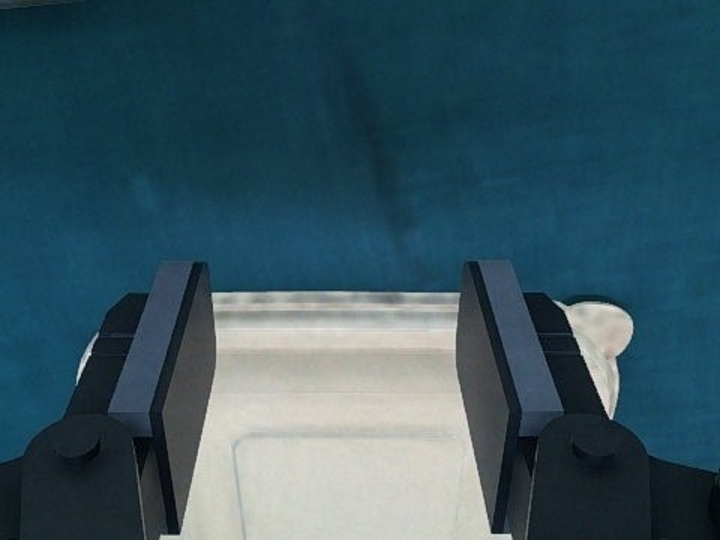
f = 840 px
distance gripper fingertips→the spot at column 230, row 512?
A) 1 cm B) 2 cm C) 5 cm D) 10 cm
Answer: D
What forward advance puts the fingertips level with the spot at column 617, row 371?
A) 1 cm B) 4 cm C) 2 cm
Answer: B
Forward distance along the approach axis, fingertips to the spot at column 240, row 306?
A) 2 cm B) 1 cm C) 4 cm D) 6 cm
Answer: C
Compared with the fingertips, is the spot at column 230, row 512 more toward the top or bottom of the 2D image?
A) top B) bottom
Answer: B
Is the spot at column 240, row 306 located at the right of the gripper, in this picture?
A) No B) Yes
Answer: A
